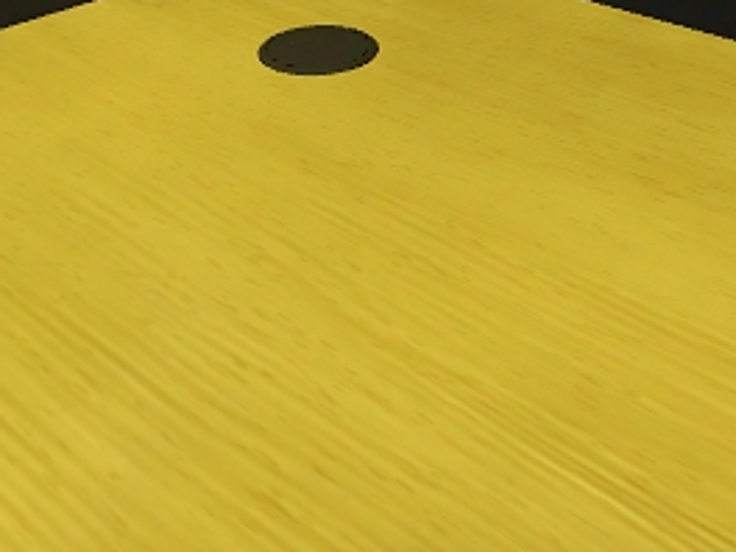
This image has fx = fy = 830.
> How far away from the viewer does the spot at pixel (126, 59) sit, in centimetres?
42.0
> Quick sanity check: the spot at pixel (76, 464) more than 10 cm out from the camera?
yes
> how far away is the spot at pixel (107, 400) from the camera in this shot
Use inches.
9.2
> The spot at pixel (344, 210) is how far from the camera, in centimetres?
30.4
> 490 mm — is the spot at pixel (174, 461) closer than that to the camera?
yes
